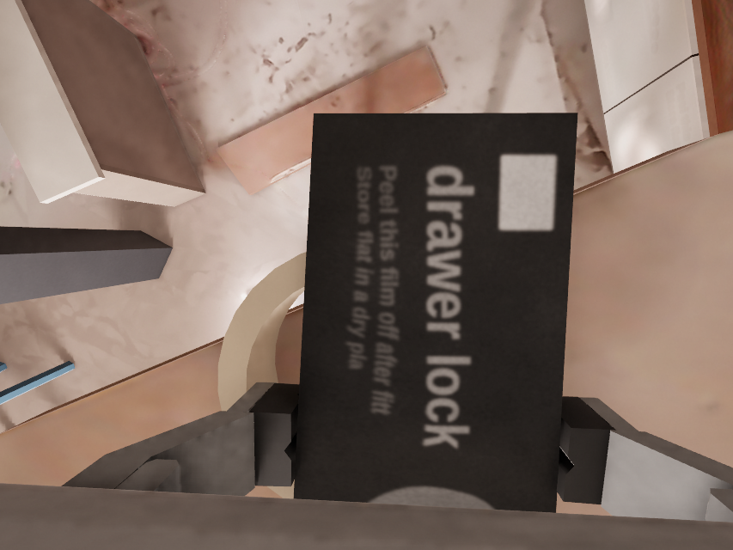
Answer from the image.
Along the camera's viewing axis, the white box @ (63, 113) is 814 mm out.
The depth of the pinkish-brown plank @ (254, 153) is 1215 mm.
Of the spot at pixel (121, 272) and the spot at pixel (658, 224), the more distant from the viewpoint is the spot at pixel (121, 272).
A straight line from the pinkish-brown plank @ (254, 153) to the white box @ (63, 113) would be 507 mm long.
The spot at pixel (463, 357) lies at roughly 67 mm from the camera.
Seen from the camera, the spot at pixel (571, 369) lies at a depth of 109 mm.
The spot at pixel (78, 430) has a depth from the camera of 138 mm.
